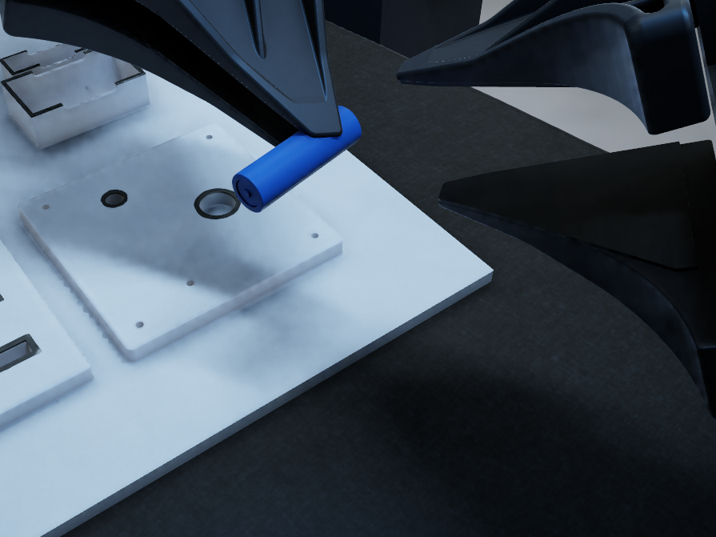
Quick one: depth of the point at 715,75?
198 mm.
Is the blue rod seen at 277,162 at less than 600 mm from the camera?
Yes.
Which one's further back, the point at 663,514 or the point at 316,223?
The point at 316,223.
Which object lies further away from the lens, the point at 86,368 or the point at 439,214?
The point at 439,214.
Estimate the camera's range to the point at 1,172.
452 mm.
